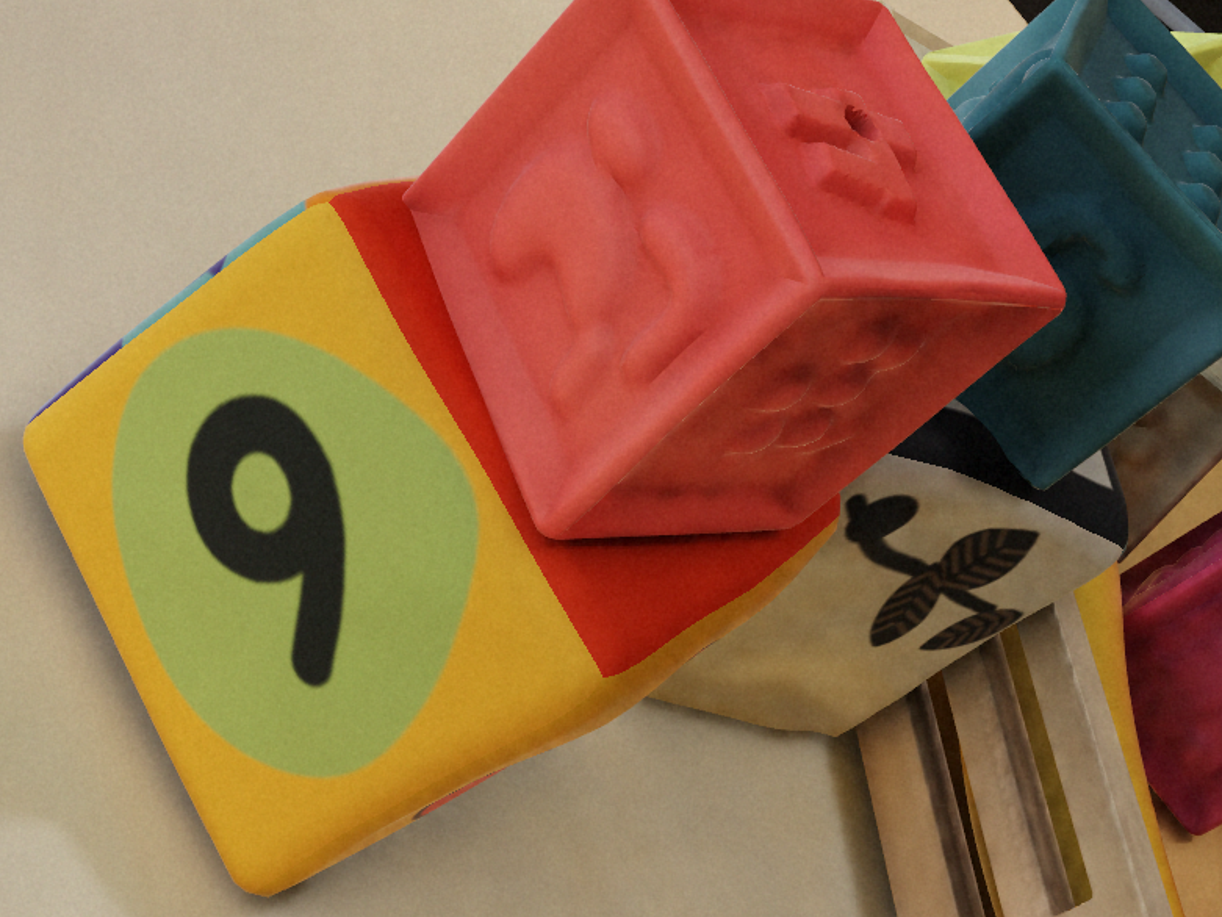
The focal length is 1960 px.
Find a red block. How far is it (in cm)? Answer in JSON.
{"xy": [676, 196], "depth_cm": 23.6}
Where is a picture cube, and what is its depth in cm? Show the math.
Pixel: (273, 398)
Endpoints: (289, 209), (565, 743)
Apparent span = √((565 − 289)² + (743 − 209)²) = 601 px
Physical span ≈ 8.0 cm
Depth = focal length × physical span ÷ apparent span = 1960 × 8.0 ÷ 601 = 26.1 cm
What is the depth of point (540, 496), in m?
0.250
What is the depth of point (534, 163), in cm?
25.2
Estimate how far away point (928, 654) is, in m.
0.382
